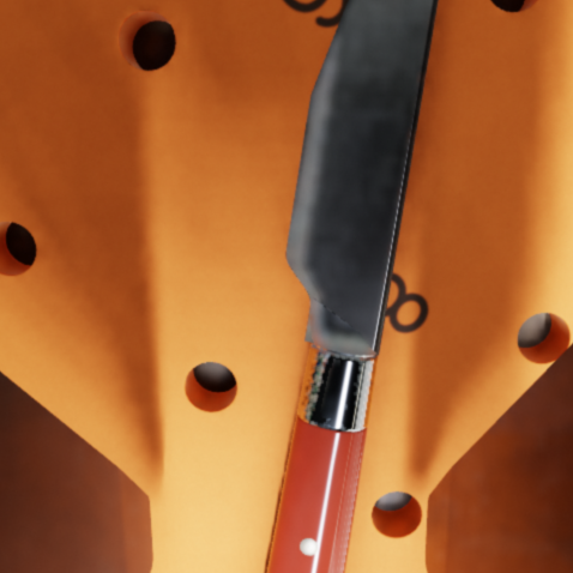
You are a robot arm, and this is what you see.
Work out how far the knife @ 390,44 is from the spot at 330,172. About 21 millimeters
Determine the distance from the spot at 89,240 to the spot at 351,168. About 43 millimeters
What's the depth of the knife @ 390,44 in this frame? About 102 millimeters
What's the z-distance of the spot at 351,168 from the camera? About 106 millimeters
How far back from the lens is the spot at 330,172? About 106 millimeters
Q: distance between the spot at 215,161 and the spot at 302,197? About 15 millimeters
